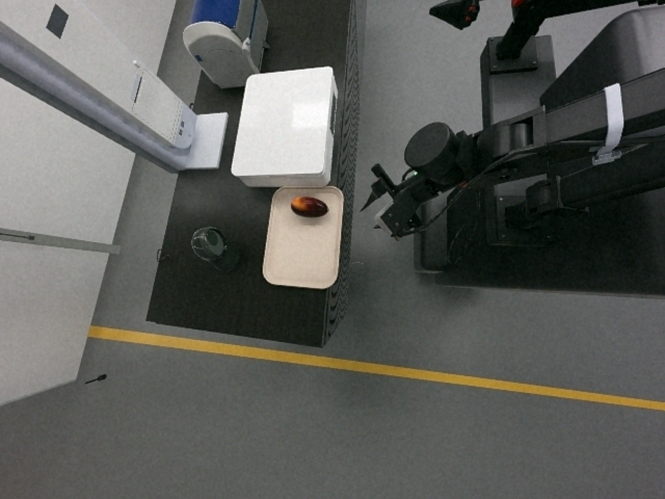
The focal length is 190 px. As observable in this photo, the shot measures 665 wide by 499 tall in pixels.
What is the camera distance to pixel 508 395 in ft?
3.979

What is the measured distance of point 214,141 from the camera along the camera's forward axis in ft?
2.514

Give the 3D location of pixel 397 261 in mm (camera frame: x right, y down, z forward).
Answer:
(489, 90, 1462)

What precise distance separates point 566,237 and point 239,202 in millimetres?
925

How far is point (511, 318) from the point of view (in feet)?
4.194

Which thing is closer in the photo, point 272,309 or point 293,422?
point 272,309

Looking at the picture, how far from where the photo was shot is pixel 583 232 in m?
0.404

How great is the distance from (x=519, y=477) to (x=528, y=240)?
1.635m

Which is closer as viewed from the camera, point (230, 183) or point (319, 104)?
point (319, 104)

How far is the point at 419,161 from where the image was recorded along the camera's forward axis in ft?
0.903

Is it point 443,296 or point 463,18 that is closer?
point 463,18

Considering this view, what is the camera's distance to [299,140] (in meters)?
0.595

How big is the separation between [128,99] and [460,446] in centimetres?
225.0

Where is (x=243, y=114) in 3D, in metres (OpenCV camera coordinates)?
(-0.297, -0.450, 0.650)

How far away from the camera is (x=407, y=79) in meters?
1.708

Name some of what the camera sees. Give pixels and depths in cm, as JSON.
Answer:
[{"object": "terminal", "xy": [107, 84], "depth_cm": 50.7}, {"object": "barcode scanner", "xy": [212, 238], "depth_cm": 57.7}, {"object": "dark red mango", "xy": [313, 204], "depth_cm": 59.5}, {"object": "scale weighing plate", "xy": [287, 103], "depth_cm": 62.7}]

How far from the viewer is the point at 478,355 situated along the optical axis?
1276 millimetres

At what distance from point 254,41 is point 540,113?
97.5cm
